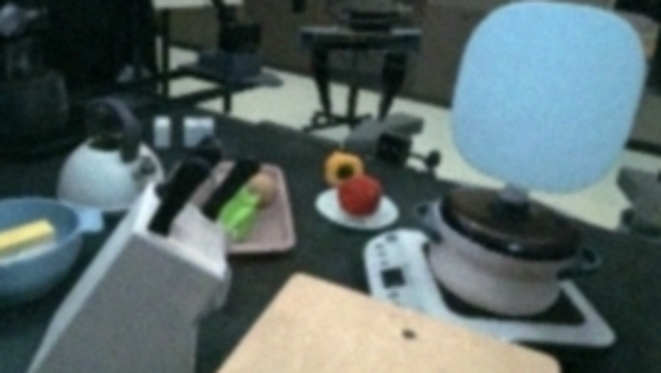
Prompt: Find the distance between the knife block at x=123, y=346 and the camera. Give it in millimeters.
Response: 326

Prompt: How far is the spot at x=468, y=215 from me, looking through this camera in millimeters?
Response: 433

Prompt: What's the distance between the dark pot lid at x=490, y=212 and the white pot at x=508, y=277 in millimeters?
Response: 55

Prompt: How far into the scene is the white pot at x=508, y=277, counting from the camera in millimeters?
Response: 416

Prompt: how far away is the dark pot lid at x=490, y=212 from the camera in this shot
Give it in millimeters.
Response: 442

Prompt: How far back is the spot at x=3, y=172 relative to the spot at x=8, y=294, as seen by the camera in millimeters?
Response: 234

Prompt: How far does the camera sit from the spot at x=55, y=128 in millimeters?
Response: 714

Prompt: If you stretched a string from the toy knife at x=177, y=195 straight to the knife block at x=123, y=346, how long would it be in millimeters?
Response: 110

